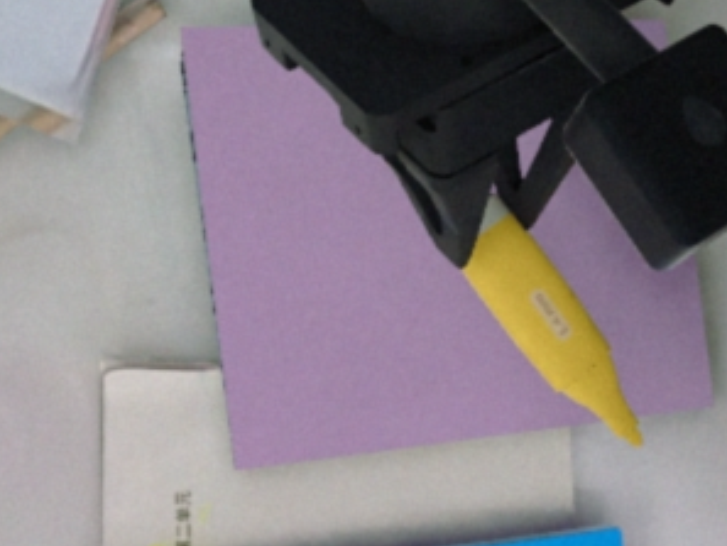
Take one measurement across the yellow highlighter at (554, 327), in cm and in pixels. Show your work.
True size ≈ 2.7 cm
Edge pixels: (522, 352), (583, 306)
Apparent size = sqrt((583 - 522)^2 + (352 - 306)^2) = 76 px
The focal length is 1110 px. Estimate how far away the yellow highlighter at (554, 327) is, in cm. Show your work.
Depth = focal length * true size / apparent size = 1110 * 2.7 / 76 = 39.4 cm
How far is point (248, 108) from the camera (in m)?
0.434
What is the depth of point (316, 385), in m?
0.437
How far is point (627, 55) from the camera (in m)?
0.252
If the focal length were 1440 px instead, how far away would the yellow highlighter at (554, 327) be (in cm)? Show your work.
Depth = focal length * true size / apparent size = 1440 * 2.7 / 76 = 51.2 cm
